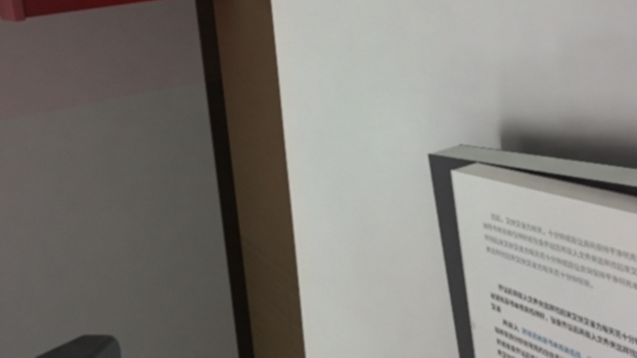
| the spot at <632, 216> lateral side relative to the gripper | right |
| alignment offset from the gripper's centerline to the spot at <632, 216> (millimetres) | 72 right; 51 down |
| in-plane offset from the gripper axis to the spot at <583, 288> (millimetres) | 62 right; 89 down |
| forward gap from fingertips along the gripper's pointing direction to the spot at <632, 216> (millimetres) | 198 |
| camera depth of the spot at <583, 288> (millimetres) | 345 |
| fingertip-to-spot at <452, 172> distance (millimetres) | 295 |
